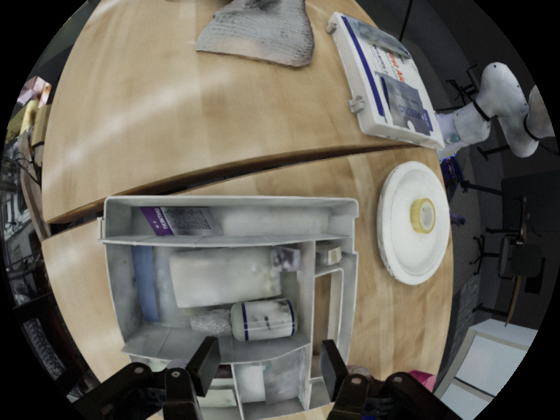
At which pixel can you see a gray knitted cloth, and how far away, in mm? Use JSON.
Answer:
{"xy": [262, 33], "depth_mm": 173}

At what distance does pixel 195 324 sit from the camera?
128mm

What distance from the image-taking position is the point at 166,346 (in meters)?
0.11

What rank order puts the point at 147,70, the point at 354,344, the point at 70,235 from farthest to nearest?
the point at 354,344 > the point at 147,70 > the point at 70,235

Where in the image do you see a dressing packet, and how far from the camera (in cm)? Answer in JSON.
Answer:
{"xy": [400, 92], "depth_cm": 19.5}

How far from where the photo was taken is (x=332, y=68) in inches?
8.11

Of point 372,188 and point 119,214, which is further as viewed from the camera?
point 372,188

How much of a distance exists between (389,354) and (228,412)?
0.773 feet

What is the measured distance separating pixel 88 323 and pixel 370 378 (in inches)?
10.53

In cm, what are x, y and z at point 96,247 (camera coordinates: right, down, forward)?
(-18.0, 3.7, 13.1)

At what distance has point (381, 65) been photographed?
0.643 feet

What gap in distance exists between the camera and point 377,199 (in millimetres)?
207

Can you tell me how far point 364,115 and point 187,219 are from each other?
21.6 cm

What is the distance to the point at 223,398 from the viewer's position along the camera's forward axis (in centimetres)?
13.0

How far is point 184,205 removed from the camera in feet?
0.50

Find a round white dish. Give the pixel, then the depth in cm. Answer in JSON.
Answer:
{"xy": [394, 207], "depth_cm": 20.0}

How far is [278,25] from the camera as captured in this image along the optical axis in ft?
0.59

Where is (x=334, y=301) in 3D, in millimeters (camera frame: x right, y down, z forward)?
(48, 81, 156)

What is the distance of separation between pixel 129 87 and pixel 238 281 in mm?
239
